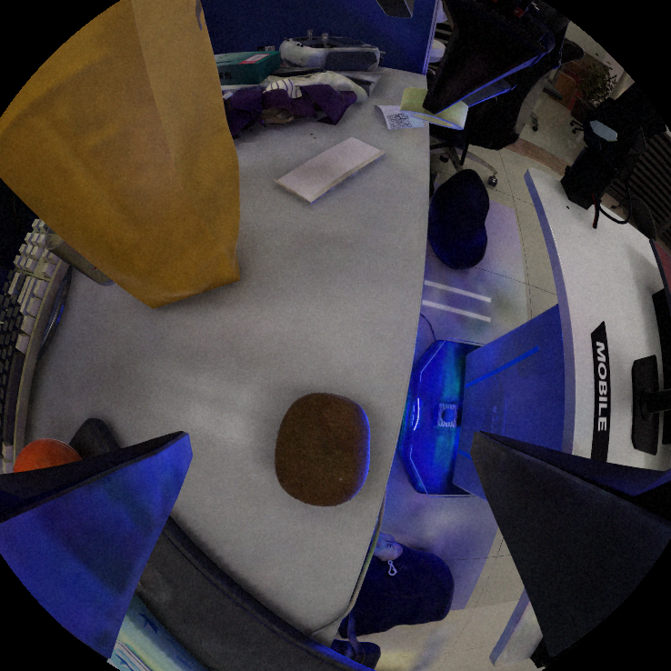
Q1. What's the length of the vector from pixel column 485, row 306 to the kiwifruit at column 337, row 449? In centimetres, please. Round it. Use a full sentence.
A1. The actual distance between pixel column 485, row 306 and the kiwifruit at column 337, row 449 is close to 110 centimeters.

Q2. The flat white rectangle at column 342, row 158 — depth? In centimetres, please. Round it. Use a full sentence.
A2. From where the picture was taken, the flat white rectangle at column 342, row 158 is about 26 centimeters away.

Q3. ok so the green medicine box at column 258, row 71 and the kiwifruit at column 337, row 449, which one is further away from the camera in this shot
Use a full sentence.
A3. Of the green medicine box at column 258, row 71 and the kiwifruit at column 337, row 449, the one sitting further away is the green medicine box.

Q4. Which is nearer in depth, pixel column 452, row 465 or pixel column 485, row 306? Use a full sentence.
A4. Between pixel column 452, row 465 and pixel column 485, row 306, the lens is nearest to pixel column 452, row 465.

Q5. Depth of pixel column 594, row 351 from the viewer? In centimetres, please. Round it. Use a full sentence.
A5. Seen from the camera, pixel column 594, row 351 lies at a depth of 19 centimeters.

